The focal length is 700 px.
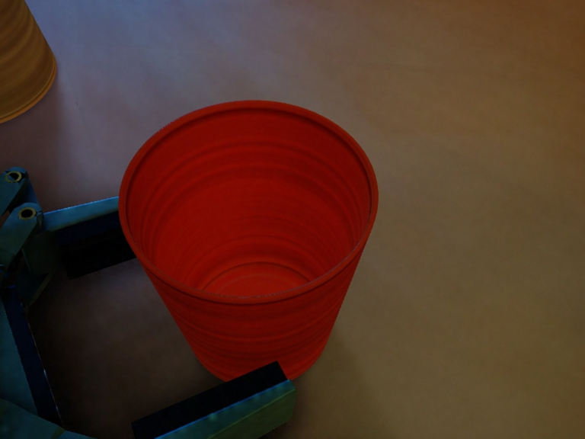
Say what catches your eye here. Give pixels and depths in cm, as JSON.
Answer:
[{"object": "orange-red plastic cup", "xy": [254, 267], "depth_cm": 28.9}]

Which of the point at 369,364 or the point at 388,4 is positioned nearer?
the point at 369,364

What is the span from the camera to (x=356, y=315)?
0.914ft

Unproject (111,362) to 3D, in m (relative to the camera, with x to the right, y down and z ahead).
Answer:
(-0.069, 0.054, 0.266)

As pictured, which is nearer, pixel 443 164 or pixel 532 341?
pixel 532 341

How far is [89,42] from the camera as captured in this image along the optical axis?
0.380 metres

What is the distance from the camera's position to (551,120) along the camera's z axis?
34.5cm

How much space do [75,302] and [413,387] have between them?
0.137 m

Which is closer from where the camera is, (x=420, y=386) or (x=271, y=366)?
(x=271, y=366)

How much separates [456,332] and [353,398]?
1.96 inches

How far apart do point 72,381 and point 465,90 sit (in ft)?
0.761

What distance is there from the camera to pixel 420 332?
27.4 centimetres

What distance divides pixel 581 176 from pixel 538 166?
0.064 ft

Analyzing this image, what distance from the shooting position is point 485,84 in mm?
360

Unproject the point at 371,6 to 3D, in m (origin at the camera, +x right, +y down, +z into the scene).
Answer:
(0.045, -0.121, 0.400)

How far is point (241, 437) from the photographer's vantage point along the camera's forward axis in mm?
223

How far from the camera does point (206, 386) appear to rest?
260mm

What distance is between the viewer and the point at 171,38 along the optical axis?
38.2 centimetres
